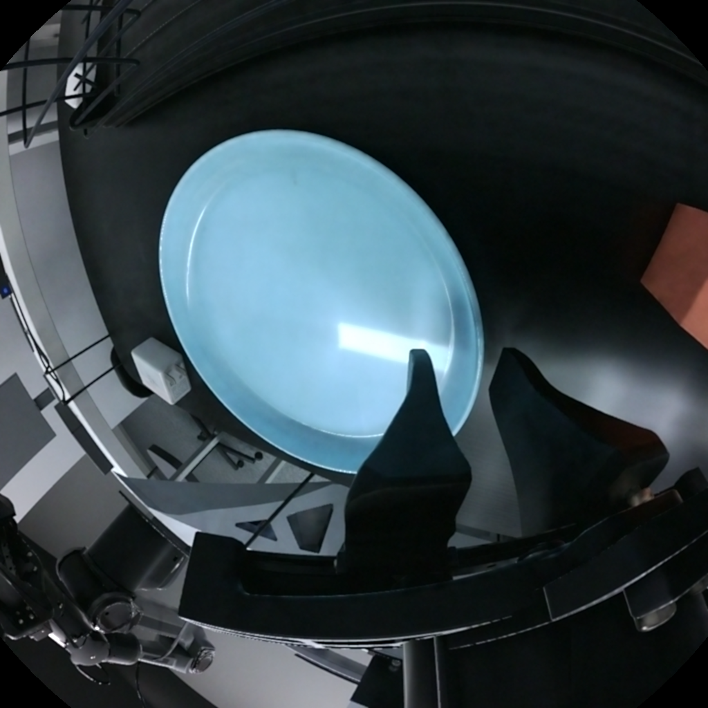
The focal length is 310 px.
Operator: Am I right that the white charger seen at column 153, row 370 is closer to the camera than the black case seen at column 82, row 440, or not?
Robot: yes
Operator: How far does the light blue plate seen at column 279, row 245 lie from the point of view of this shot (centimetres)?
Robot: ~13.5 centimetres
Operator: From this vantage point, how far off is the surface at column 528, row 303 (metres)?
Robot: ~0.105 metres
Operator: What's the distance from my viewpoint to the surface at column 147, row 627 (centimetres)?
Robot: ~23.1 centimetres
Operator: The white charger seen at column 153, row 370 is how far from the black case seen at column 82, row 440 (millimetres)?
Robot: ~464 millimetres
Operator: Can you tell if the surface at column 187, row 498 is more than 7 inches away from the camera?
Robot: yes
